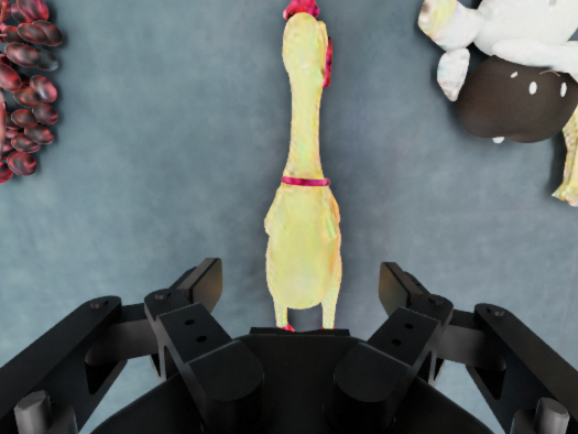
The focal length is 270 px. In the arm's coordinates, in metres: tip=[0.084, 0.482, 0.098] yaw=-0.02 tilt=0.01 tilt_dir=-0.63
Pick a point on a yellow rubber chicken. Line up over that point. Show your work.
Yellow rubber chicken: at (301, 267)
Going straight down, the gripper lands at: (301, 239)
Gap right in the image ≈ 0.000 m
Gap up in the image ≈ -0.023 m
Image right, in the arm's axes = (cos(yaw), sin(yaw)) = (cos(-0.02), sin(-0.02)) = (1.000, -0.020)
Image up, in the arm's axes = (-sin(yaw), cos(yaw)) = (0.020, 1.000)
Move = gap right · image right + gap up · image up = 0.000 · (1.000, -0.020) + (-0.023) · (0.020, 1.000) = (0.000, -0.023) m
Goal = tip + move = (0.084, 0.482) + (0.000, -0.023) = (0.084, 0.459) m
Length of the move = √(0.000² + (-0.023)²) = 0.023 m
Lined up to begin with (within 0.02 m)? 0.023 ≥ 0.02, so no
